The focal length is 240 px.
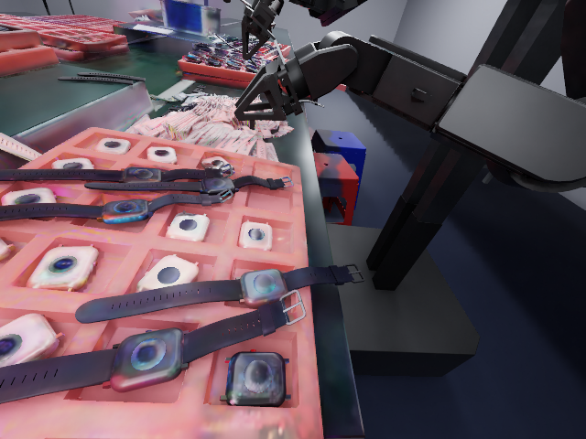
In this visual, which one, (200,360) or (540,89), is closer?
(200,360)

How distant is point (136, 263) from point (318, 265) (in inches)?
8.00

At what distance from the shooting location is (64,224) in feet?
0.78

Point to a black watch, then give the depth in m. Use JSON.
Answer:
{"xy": [127, 208], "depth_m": 0.264}

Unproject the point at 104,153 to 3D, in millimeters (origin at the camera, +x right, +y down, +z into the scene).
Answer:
(-261, -92, 338)

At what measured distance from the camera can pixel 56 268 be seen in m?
0.21

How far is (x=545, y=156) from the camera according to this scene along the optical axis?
10.74 inches

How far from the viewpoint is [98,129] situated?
382mm

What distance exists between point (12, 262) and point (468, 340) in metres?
1.12

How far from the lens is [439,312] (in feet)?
3.00

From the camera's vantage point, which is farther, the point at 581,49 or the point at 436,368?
the point at 436,368

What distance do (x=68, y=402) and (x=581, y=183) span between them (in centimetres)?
50.6

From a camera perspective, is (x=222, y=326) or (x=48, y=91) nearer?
(x=222, y=326)

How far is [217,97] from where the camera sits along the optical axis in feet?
2.46

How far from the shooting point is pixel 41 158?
0.30 metres

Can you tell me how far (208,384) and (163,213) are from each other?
0.19 m

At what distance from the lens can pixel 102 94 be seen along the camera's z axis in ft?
1.45

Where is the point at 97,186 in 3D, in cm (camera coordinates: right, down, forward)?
(-21.9, -3.7, 27.3)
